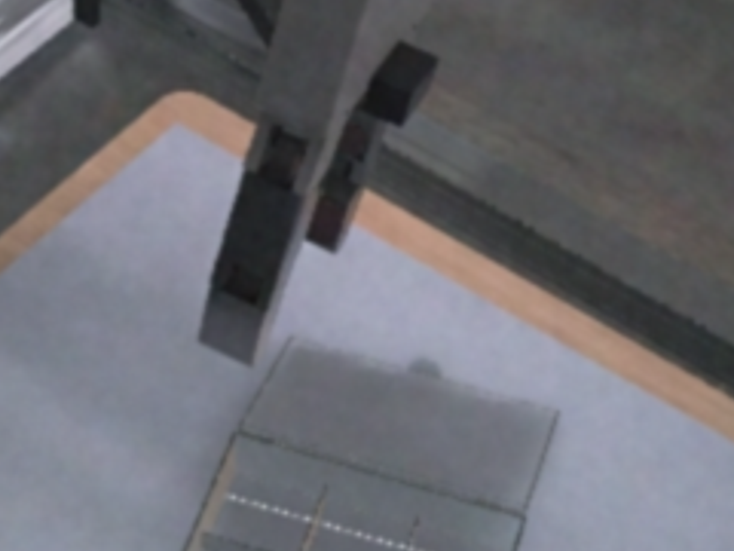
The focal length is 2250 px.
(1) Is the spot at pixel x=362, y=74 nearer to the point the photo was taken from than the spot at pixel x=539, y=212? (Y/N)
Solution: Y
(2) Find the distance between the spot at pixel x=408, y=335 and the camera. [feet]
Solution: around 4.8 ft
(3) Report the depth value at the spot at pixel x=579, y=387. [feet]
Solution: around 4.7 ft
